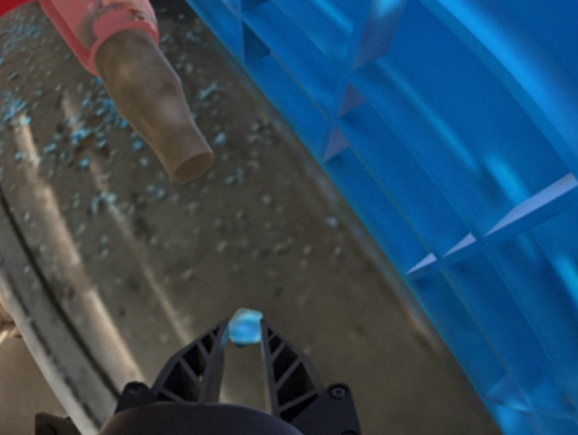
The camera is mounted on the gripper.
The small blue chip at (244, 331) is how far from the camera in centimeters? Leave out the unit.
16.2
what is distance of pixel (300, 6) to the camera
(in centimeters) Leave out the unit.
11.9
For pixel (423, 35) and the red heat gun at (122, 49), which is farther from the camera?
red heat gun at (122, 49)
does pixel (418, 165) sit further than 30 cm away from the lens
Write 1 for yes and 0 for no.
0
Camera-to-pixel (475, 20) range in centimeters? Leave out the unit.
6.5
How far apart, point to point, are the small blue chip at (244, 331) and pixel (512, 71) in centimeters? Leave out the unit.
14.1
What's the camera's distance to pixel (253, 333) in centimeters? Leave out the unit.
16.2
